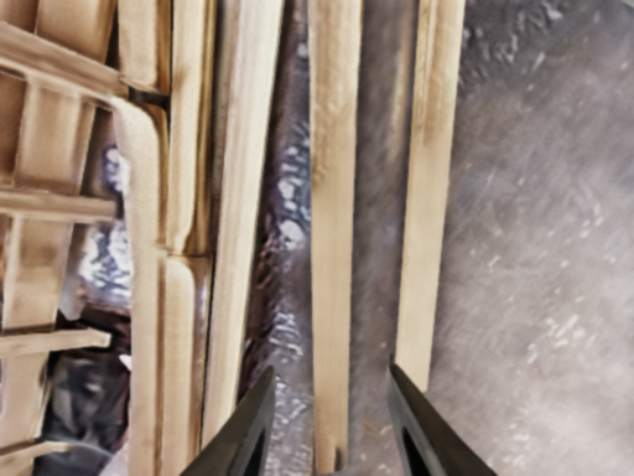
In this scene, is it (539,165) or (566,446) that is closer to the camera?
(539,165)

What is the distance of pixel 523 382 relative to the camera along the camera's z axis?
15.8cm

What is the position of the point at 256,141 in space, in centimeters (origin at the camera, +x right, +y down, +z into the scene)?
(-3.4, -5.5, 11.6)

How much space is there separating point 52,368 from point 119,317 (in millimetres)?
73

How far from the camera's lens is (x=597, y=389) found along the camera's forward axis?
158 millimetres

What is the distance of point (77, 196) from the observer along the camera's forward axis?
131 millimetres

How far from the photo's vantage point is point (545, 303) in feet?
0.479

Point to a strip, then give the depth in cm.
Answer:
(337, 53), 10.9 cm

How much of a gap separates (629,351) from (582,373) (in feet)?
0.118

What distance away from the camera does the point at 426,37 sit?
0.344ft

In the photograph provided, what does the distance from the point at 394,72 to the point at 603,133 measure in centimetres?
13.5

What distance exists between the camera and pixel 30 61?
102 millimetres

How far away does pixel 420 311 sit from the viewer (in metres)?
0.135

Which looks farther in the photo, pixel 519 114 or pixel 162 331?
pixel 162 331

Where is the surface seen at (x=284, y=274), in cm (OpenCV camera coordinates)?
(-2.4, 2.6, 14.6)

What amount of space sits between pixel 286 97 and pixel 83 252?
183 millimetres

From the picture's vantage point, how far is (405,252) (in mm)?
131

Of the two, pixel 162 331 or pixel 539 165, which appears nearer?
pixel 539 165
